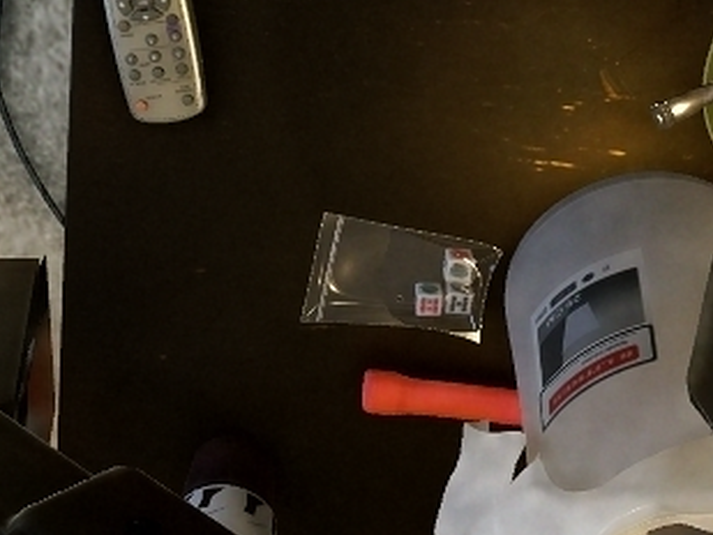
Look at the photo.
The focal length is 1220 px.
**Question:** Which is nearer in depth, the badminton racket @ <434, 395> or point <587, 254>?
**Answer:** Between the badminton racket @ <434, 395> and point <587, 254>, the one closer to the camera is point <587, 254>.

**Question:** Which is nearer in depth, the clear plastic zip bag @ <434, 284> or point <333, 522>?
**Answer:** Between the clear plastic zip bag @ <434, 284> and point <333, 522>, the one closer to the camera is the clear plastic zip bag @ <434, 284>.

**Question:** Which is nearer in depth, point <631, 510> or point <229, 503>?
**Answer:** Between point <631, 510> and point <229, 503>, the one closer to the camera is point <631, 510>.

**Question:** Which is nearer in depth, point <328, 492> or point <349, 81>?
**Answer:** Between point <328, 492> and point <349, 81>, the one closer to the camera is point <349, 81>.

**Question:** Give the depth of point <393, 409> relative to the camera. In millimetres, please.
**Answer:** From the lens, point <393, 409> is about 825mm away.

**Question:** Determine the distance from the badminton racket @ <434, 395> to the clear plastic zip bag @ <434, 284>. In millimetres, please.
**Answer:** Measured in 3D, the distance from the badminton racket @ <434, 395> to the clear plastic zip bag @ <434, 284> is 81mm.

**Question:** Work out how far point <393, 409> is from point <229, 503>. In millimetres, please.
**Answer:** Measured point to point, point <393, 409> and point <229, 503> are 126mm apart.

